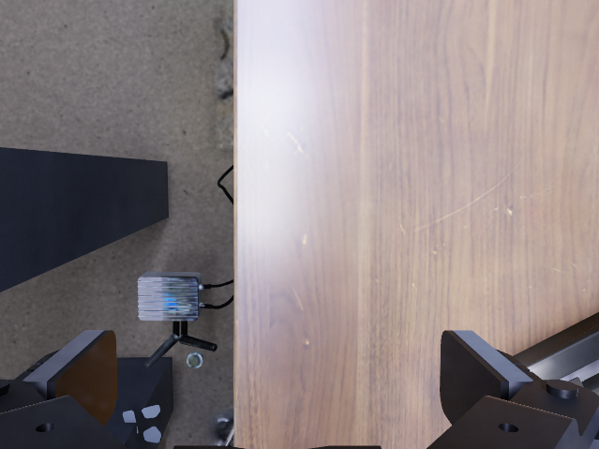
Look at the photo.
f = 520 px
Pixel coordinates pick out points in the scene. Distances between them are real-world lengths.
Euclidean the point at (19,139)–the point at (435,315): 118 centimetres
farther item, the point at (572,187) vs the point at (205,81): the point at (205,81)
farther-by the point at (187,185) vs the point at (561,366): 86 centimetres
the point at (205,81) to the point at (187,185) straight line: 26 centimetres
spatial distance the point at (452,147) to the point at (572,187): 11 centimetres
